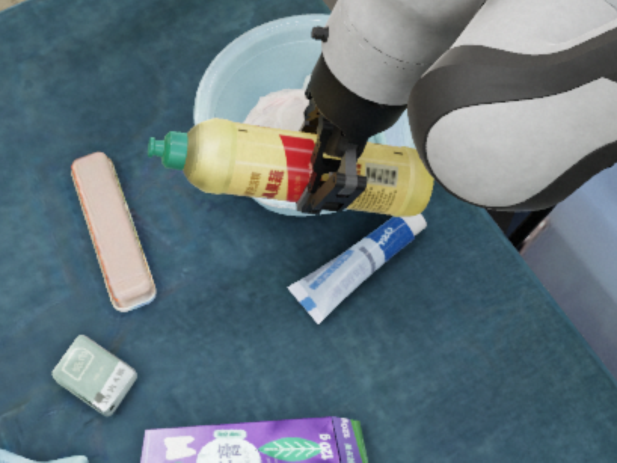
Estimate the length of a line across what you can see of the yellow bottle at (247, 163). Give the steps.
Physical size ~ 5.9 cm
Opposite edges: (242, 195), (254, 125)
Apparent size = sqrt((254 - 242)**2 + (195 - 125)**2) = 71 px
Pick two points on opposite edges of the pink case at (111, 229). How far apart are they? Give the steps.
Physical size ~ 4.3 cm
Opposite edges: (93, 235), (131, 223)
Apparent size = sqrt((131 - 93)**2 + (235 - 223)**2) = 40 px
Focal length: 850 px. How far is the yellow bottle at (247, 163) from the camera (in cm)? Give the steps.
Depth = focal length * physical size / apparent size = 850 * 5.9 / 71 = 70.6 cm
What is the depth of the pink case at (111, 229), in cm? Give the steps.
Depth = focal length * physical size / apparent size = 850 * 4.3 / 40 = 91.4 cm
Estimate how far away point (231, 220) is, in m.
0.962
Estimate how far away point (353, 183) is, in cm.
63.0
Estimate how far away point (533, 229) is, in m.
1.043
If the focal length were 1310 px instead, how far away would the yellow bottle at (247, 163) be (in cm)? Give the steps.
Depth = focal length * physical size / apparent size = 1310 * 5.9 / 71 = 108.9 cm
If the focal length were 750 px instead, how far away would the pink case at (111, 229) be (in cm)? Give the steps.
Depth = focal length * physical size / apparent size = 750 * 4.3 / 40 = 80.6 cm
